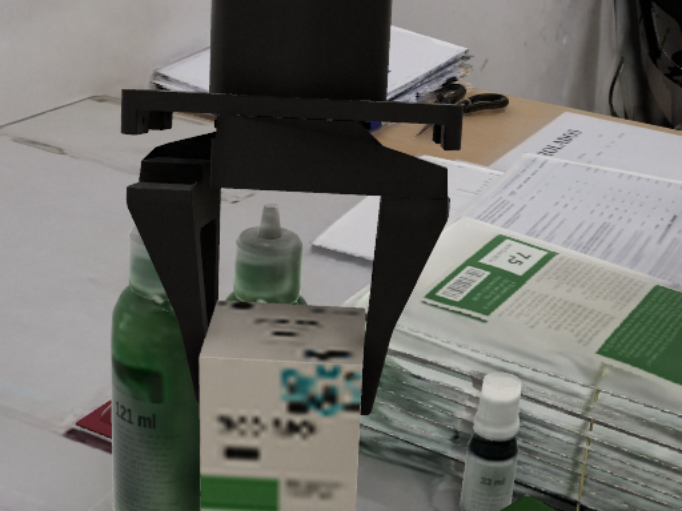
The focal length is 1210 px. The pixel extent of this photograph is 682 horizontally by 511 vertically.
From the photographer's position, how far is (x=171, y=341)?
1.658ft

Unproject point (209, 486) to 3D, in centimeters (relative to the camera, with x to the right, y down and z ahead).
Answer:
(-4.2, 7.4, 38.7)

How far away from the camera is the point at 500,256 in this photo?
69.9 cm

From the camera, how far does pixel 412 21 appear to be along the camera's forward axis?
1885 mm

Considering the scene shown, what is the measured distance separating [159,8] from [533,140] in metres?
0.432

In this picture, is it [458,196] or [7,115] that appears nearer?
[458,196]

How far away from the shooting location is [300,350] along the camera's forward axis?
14.73 inches

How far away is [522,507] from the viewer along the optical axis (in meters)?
0.550

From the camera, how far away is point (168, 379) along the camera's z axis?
512 millimetres

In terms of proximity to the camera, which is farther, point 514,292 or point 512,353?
point 514,292

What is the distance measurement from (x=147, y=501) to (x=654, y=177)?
641mm

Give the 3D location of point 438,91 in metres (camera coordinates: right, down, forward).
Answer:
(0.116, -0.195, 1.436)

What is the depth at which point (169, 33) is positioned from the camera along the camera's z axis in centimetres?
134.6

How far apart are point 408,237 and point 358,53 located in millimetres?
57

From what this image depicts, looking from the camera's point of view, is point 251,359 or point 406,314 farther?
point 406,314

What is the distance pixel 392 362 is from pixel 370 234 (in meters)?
0.292

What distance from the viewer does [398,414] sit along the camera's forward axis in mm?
664
